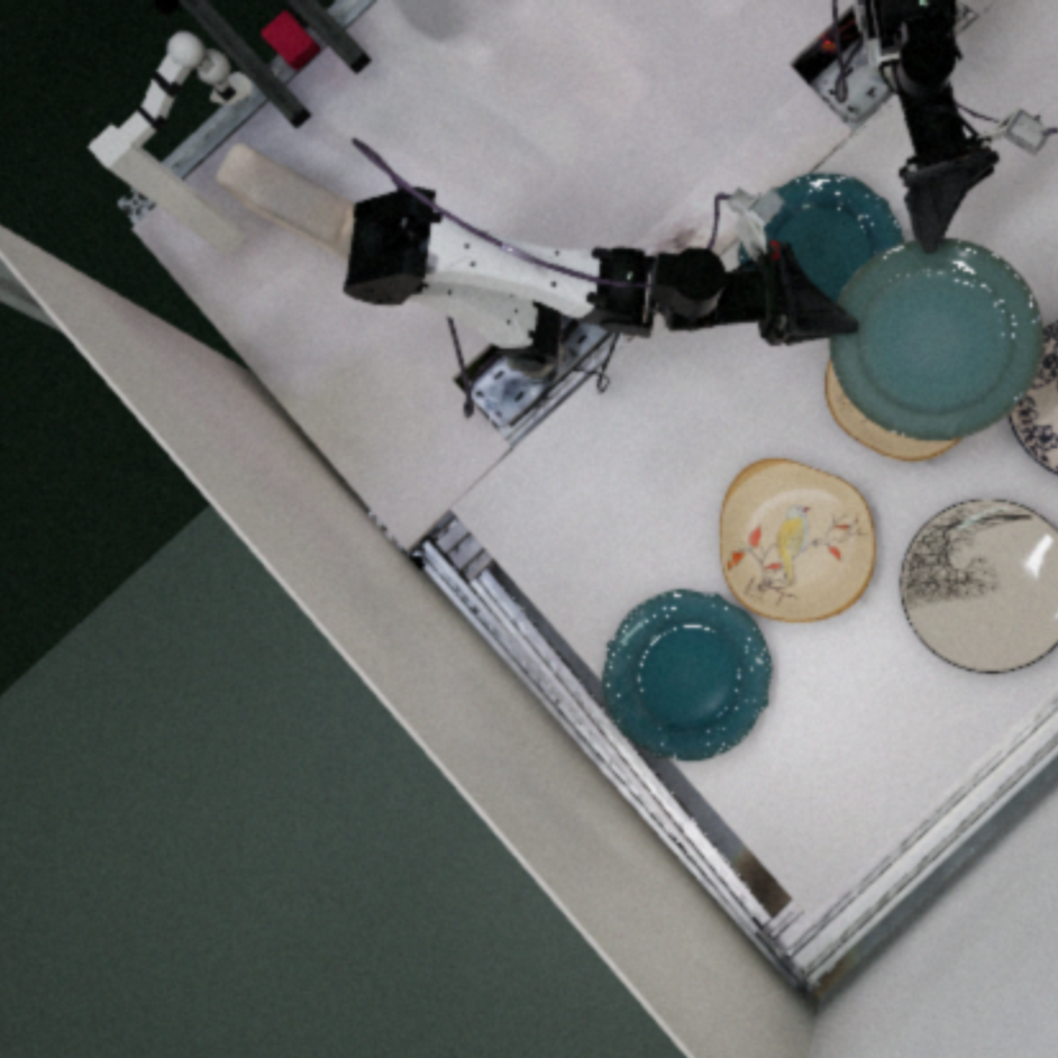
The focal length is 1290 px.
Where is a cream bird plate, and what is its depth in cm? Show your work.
Position in the image: (803, 534)
Edge pixels: (797, 461), (797, 622)
Size in pixels = 622 - 461 = 161 px
Physical size ~ 20.3 cm
Depth = focal length * physical size / size in pixels = 1290 * 20.3 / 161 = 162.7 cm
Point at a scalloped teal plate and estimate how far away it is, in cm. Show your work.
Position in the image: (664, 690)
Edge pixels: (686, 589), (686, 760)
Size in pixels = 760 - 589 = 171 px
Physical size ~ 21.3 cm
Depth = focal length * physical size / size in pixels = 1290 * 21.3 / 171 = 160.7 cm
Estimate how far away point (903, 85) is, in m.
1.359
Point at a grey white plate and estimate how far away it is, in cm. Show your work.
Position in the image: (1002, 577)
Edge pixels: (926, 522), (1052, 649)
Size in pixels = sqrt((1052 - 926)**2 + (649 - 522)**2) = 179 px
Physical size ~ 21.6 cm
Depth = focal length * physical size / size in pixels = 1290 * 21.6 / 179 = 155.7 cm
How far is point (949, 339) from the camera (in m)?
1.405
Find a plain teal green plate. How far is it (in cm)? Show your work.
Position in the image: (979, 329)
Edge pixels: (830, 339), (1041, 339)
Size in pixels = 1041 - 830 = 211 px
Physical size ~ 22.6 cm
Depth = focal length * physical size / size in pixels = 1290 * 22.6 / 211 = 138.2 cm
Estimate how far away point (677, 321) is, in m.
1.372
